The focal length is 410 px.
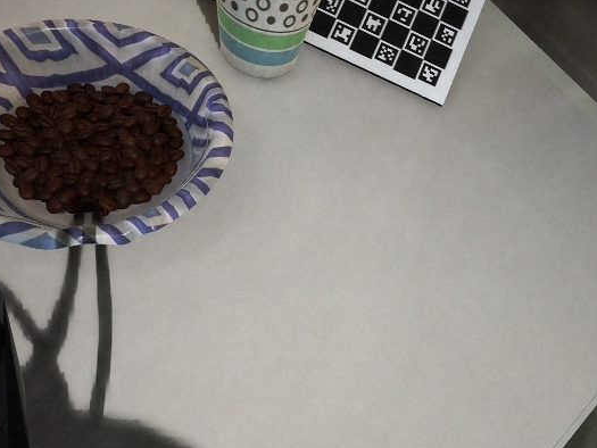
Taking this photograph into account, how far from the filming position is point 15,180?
221 millimetres

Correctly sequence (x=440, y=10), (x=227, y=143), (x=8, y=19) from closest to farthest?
1. (x=227, y=143)
2. (x=8, y=19)
3. (x=440, y=10)

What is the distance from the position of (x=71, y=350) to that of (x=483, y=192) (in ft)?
0.933

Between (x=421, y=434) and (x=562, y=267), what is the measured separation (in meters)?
0.167

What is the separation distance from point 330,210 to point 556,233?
0.179m

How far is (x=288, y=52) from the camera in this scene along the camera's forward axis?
294mm

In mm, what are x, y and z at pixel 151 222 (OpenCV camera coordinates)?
(-70, -1, 199)

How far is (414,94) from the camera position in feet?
1.117

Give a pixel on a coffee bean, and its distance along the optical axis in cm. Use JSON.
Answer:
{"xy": [11, 166], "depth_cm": 22.3}

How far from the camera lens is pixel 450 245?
0.903 feet

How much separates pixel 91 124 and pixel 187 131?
0.174 feet

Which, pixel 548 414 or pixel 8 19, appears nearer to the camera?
pixel 548 414

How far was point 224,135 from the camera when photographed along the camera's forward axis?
231 millimetres

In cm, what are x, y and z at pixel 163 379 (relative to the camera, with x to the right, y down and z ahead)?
(-6.6, 7.6, 20.1)

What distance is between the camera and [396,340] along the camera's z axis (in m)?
0.235

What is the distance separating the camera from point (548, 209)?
0.311 m

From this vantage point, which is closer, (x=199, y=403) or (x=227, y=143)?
(x=199, y=403)

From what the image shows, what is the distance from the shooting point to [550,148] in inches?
13.64
